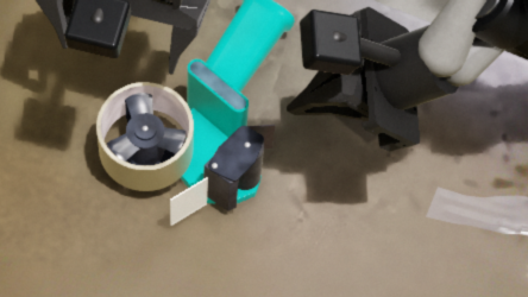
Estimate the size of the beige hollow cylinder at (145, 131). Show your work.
Physical size ≈ 9.6 cm
Edges: (145, 82), (145, 191)
Size in the image = 191 − 82 = 109 px
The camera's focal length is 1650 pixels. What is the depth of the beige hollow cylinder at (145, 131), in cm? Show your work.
Depth = focal length × physical size ÷ size in the image = 1650 × 9.6 ÷ 109 = 145.3 cm
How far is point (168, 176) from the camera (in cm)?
144.8
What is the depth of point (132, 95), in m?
1.454
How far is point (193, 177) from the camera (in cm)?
148.4
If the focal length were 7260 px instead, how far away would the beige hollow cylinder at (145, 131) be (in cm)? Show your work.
Depth = focal length × physical size ÷ size in the image = 7260 × 9.6 ÷ 109 = 639.4 cm
